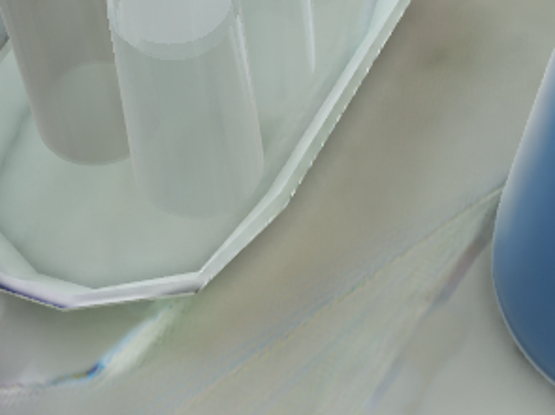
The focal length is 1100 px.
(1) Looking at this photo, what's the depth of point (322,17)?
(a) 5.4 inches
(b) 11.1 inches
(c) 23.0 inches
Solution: c
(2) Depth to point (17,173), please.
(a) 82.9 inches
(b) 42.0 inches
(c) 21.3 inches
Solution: c
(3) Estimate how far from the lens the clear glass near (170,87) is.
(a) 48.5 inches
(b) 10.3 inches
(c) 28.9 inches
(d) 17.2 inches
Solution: d
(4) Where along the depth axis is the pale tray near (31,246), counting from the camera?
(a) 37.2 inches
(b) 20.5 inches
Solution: b
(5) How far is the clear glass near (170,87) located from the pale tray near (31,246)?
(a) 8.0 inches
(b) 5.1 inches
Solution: b
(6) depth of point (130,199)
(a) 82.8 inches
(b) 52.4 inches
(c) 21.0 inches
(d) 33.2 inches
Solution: c
